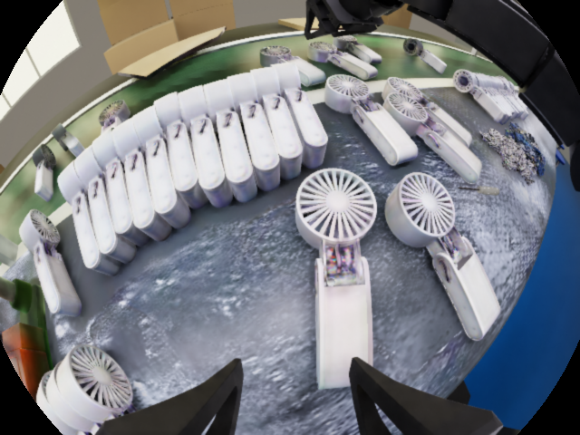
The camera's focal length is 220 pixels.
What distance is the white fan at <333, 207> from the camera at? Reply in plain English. The white fan at <333, 207> lies at roughly 165 mm from the camera.
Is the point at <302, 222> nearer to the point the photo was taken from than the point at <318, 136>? yep
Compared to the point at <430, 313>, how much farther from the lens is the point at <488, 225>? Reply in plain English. The point at <488, 225> is farther from the camera than the point at <430, 313> by 41 mm.
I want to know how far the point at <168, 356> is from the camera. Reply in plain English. In this image, the depth of the point at <168, 356> is roughly 137 mm.
